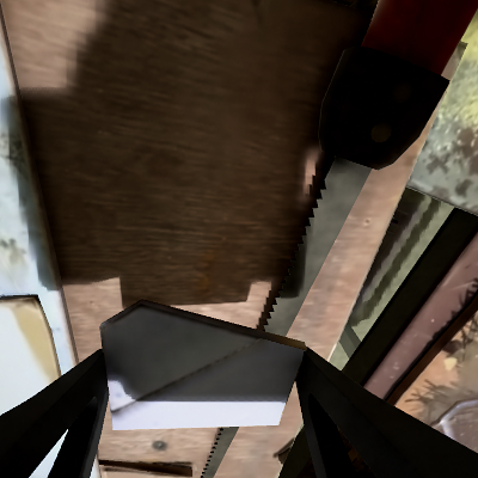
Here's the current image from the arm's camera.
> Find the real distance, not the image one, between the red-handled hand saw at (379,86) and the pointed scrap at (152,387). Report lengths in m. Number only.
0.122
> What would the pointed scrap at (152,387) measure tip to tip? Report lengths in m. Number only.
0.063
